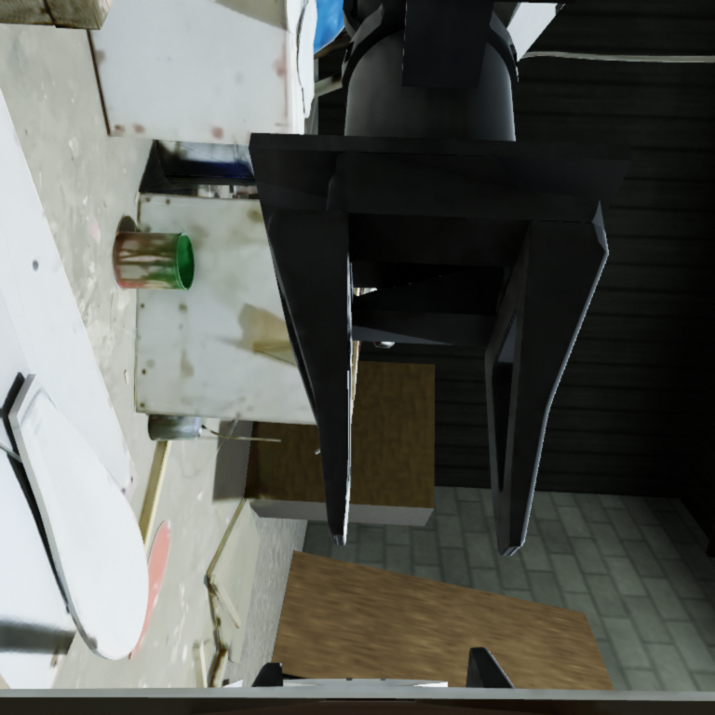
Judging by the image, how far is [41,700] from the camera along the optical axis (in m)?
0.054

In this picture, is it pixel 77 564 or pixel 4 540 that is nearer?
pixel 4 540

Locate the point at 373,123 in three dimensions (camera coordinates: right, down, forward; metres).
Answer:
(0.005, -0.070, 0.190)

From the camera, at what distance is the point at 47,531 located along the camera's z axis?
0.253m

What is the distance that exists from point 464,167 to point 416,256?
27mm

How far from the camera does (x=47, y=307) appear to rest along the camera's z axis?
0.254 metres

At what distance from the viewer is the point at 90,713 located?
61 millimetres

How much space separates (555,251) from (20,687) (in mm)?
250

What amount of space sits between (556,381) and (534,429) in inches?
0.50

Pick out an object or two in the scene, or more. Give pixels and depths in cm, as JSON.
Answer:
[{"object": "paint can", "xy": [175, 249], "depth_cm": 108.5}, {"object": "white fan blade", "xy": [111, 543], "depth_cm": 31.4}, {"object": "pale batten", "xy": [153, 506], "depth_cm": 129.5}]

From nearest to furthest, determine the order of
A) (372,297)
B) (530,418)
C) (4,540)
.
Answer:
1. (530,418)
2. (372,297)
3. (4,540)

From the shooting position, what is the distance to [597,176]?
17.4cm

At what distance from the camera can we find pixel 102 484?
0.298 m

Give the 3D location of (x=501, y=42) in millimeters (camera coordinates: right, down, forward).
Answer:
(47, -103, 208)

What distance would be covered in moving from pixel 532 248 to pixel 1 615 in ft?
0.729

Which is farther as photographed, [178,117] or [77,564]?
[178,117]

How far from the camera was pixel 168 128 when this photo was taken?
1.038 metres

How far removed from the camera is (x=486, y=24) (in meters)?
0.152
